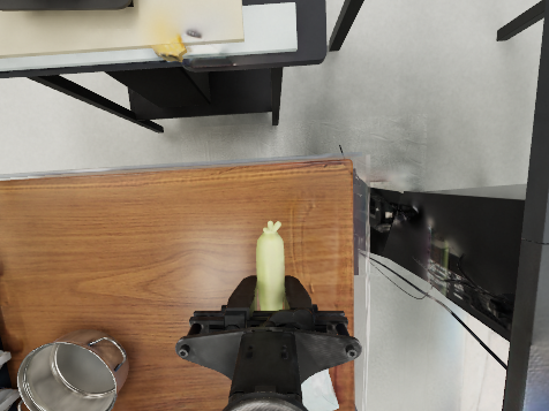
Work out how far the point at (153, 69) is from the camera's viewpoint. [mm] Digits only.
471

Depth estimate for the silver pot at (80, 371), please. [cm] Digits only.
24.2

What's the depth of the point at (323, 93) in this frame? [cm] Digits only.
86.3

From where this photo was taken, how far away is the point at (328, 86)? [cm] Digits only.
86.0

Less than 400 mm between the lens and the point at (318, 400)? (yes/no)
yes

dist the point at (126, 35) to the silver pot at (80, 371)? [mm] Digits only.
365

